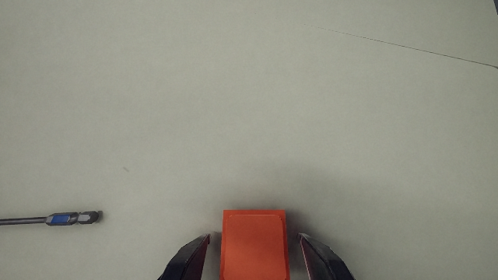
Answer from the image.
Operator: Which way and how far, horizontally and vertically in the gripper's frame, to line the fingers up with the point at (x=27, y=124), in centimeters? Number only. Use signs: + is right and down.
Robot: -17.5, -5.7
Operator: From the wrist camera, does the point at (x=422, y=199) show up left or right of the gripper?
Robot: right
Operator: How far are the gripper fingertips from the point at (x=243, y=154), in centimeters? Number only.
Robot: 5.1
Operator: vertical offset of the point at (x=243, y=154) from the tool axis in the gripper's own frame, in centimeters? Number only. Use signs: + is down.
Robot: -3.8
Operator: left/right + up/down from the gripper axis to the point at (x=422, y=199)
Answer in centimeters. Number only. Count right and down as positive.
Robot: 10.5, -1.5
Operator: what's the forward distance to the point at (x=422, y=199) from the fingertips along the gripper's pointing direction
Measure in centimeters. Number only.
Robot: 1.4
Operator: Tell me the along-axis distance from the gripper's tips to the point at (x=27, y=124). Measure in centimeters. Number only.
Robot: 5.0
